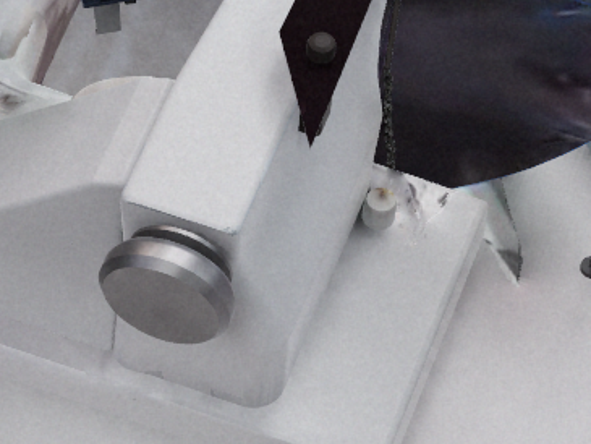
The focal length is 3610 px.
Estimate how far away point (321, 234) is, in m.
2.329
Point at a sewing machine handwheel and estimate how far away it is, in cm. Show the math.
Position in the image: (156, 277)
Edge pixels: (108, 253), (232, 315)
Apparent size = sqrt((232 - 108)^2 + (315 - 253)^2) = 139 px
Actual size ≈ 8.4 cm
Distance = focal length * actual size / apparent size = 3610 * 8.4 / 139 = 218.2 cm
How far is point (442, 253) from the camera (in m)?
2.414
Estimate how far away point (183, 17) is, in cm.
302.8
